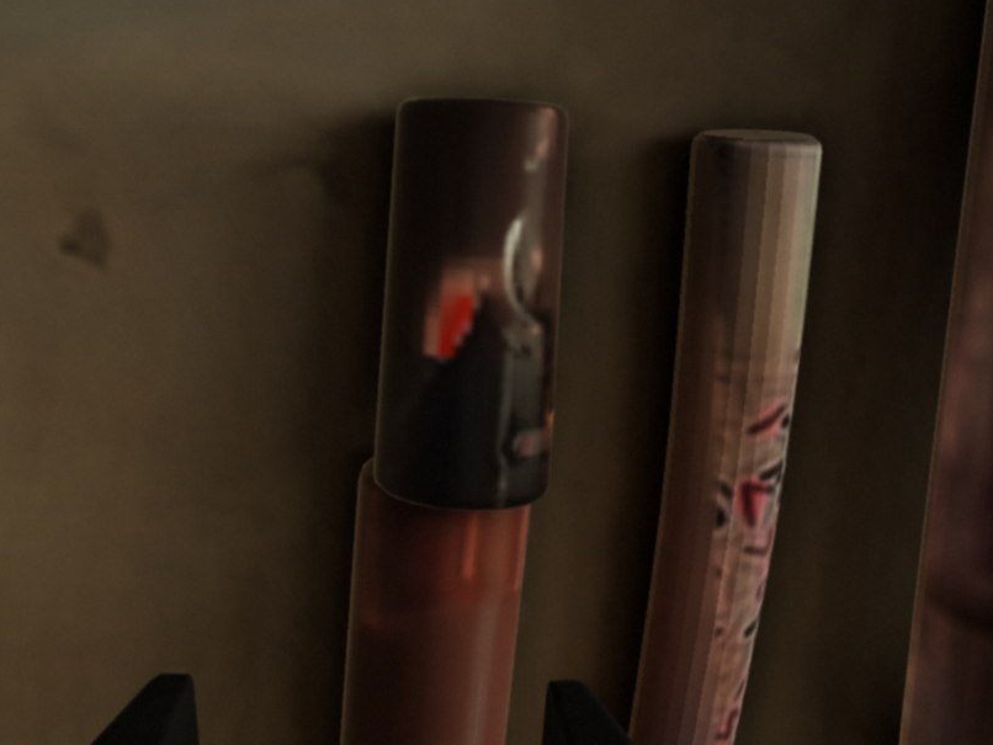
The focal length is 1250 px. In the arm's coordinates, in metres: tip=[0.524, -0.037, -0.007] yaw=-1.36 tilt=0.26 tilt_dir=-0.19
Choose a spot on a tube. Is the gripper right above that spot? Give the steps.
Tube: pixel (722, 596)
Spot straight below the gripper: (337, 514)
Offset right in the picture ≈ 0.044 m
Offset up in the picture ≈ -0.005 m
Picture right, in the arm's axes = (cos(yaw), sin(yaw)) = (cos(-1.36), sin(-1.36)) = (0.209, -0.978)
Picture up, in the arm's axes = (-sin(yaw), cos(yaw)) = (0.978, 0.209)
Move = offset right × picture right + offset up × picture up = 0.044 × (0.209, -0.978) + (-0.005) × (0.978, 0.209) = (0.004, -0.044) m
Goal = tip + move = (0.524, -0.037) + (0.004, -0.044) = (0.528, -0.081) m
Length of the move = √(0.004² + (-0.044)²) = 0.044 m
Lined up (within 0.02 m)? 0.044 ≥ 0.02, so no
